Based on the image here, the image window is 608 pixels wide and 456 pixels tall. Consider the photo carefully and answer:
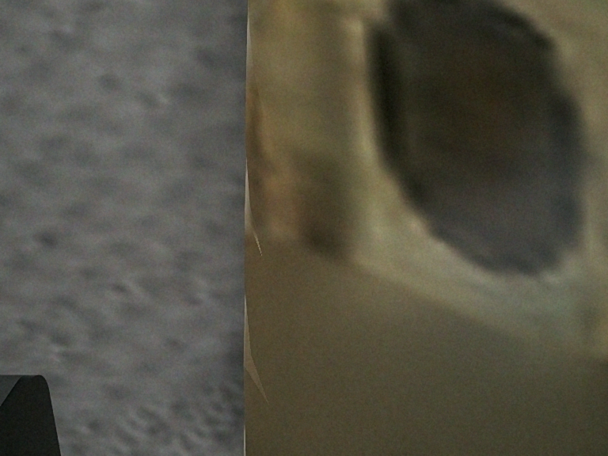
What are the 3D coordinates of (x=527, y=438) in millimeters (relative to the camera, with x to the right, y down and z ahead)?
(31, 29, 89)

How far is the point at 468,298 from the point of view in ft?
0.278

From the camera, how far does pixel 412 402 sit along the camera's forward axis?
0.088 meters

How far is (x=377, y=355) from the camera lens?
87 mm

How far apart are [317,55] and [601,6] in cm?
3.3

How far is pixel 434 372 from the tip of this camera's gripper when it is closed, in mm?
14

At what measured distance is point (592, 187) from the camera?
8.0 centimetres

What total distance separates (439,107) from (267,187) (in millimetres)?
23

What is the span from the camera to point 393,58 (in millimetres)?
78

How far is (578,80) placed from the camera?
0.077 meters

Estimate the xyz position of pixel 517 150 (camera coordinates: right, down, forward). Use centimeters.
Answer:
(2.6, -0.9, 8.0)

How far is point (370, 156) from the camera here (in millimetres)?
80

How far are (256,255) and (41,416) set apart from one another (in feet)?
0.117

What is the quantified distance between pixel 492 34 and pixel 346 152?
0.072 feet

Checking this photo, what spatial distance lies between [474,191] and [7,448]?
0.064 metres

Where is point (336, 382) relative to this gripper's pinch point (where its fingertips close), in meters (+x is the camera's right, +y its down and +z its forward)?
(-0.004, -0.005, -0.008)

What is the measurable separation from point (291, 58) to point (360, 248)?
0.99 inches

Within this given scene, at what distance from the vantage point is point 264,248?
0.084 metres

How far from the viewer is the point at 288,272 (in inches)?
3.32

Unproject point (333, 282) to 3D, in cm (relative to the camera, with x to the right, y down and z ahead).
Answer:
(0.4, 0.7, 8.5)
